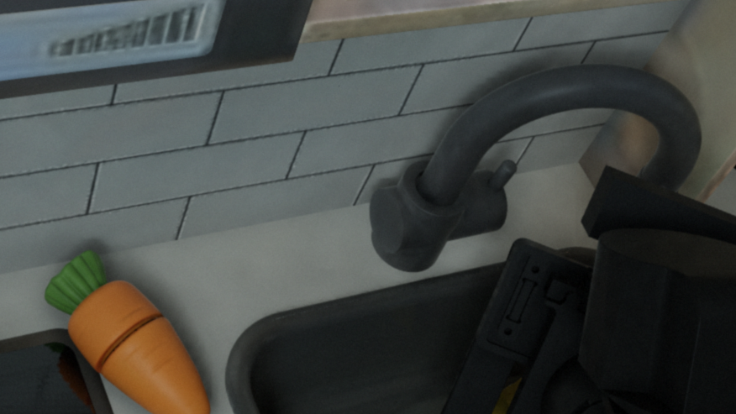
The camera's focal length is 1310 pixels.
how far apart the orange toy carrot at (151,348) and the tap spout at (679,149)
A. 492 millimetres
B. 259 millimetres
C. 136 millimetres
B. 259 millimetres
how far apart pixel (454,238) and the tap lever at (495,196)
A. 29 millimetres
B. 53 millimetres
C. 16 millimetres
A. 29 millimetres
how far apart pixel (111,390) and pixel (23,147)
A. 254 millimetres
B. 118 millimetres
B. 118 millimetres
how far apart pixel (470,270) and pixel (451,62)
A. 55 millimetres
B. 118 millimetres
C. 80 millimetres
B. 118 millimetres
